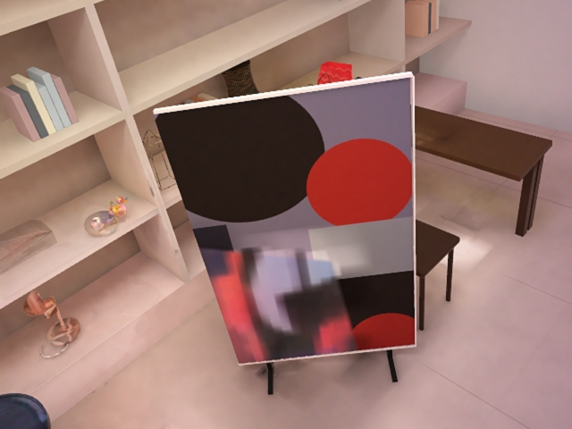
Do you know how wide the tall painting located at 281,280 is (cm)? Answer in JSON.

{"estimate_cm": 90}

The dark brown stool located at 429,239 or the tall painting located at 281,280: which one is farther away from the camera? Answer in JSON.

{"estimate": "dark brown stool"}

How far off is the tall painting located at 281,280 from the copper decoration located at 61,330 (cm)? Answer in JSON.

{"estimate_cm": 130}

